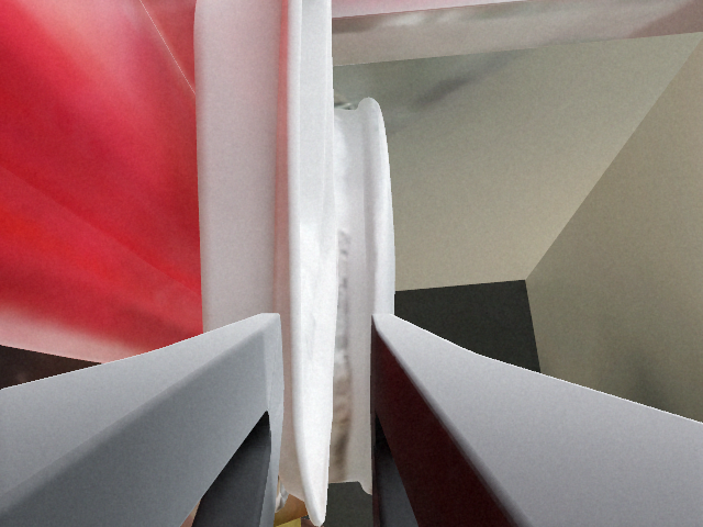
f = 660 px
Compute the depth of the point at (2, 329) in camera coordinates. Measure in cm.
Depth: 11 cm.
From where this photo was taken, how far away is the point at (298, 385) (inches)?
Somewhere near 4 in.
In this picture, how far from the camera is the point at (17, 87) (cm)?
7 cm.
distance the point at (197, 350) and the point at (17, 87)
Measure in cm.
Around 4 cm.
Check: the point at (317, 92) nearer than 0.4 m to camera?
yes
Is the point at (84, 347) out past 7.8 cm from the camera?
yes
